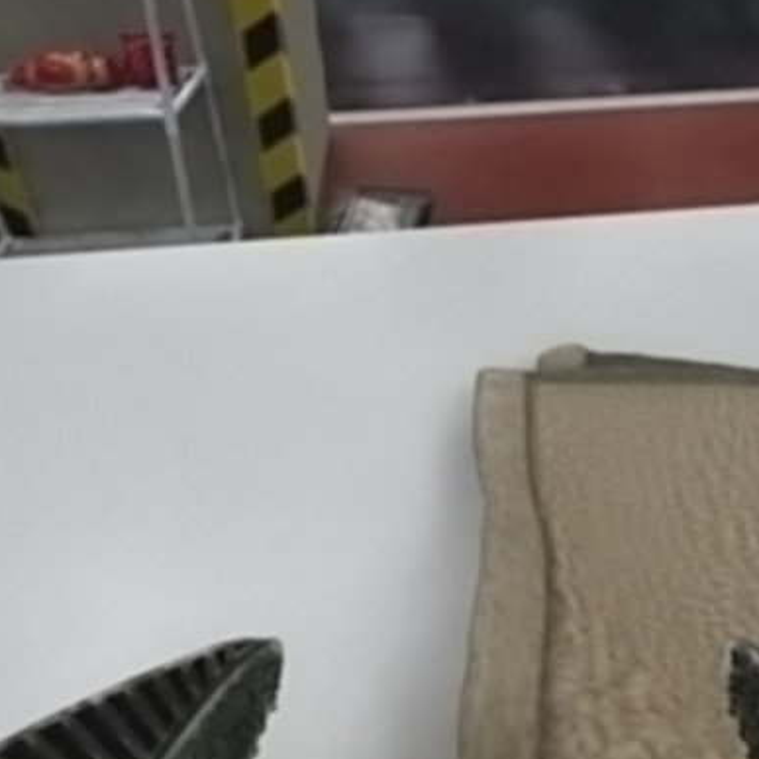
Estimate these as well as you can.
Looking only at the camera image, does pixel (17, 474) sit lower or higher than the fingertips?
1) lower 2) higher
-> 2
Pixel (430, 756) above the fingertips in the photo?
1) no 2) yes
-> 1
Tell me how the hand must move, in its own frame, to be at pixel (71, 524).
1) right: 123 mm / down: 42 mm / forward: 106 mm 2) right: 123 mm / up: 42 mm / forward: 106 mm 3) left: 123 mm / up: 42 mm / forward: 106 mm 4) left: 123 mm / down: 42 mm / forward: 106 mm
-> 4
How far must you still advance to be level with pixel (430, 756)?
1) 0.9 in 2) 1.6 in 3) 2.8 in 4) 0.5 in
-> 2
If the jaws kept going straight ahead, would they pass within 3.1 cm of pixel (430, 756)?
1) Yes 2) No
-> 2
